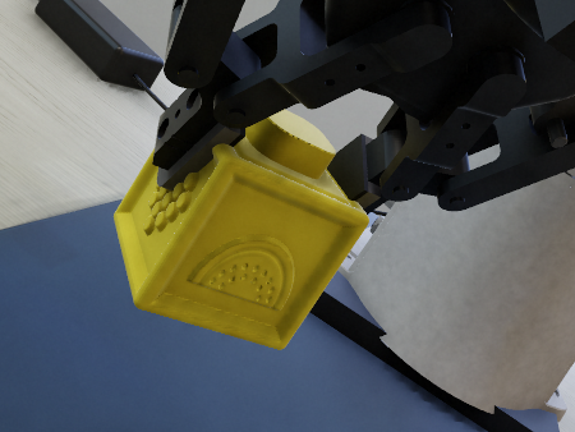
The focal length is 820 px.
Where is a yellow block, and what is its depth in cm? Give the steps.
Pixel: (277, 187)
Edges: (172, 319), (305, 120)
Size in the image = √((305 − 172)² + (319 − 120)²) = 239 px
Real size ≈ 7.1 cm
Distance from the camera = focal length × real size ÷ size in the image = 820 × 7.1 ÷ 239 = 24.4 cm
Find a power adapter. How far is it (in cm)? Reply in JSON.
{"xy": [92, 27], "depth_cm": 62.9}
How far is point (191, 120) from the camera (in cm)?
22.5
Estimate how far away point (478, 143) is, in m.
0.265
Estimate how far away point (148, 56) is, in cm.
63.9
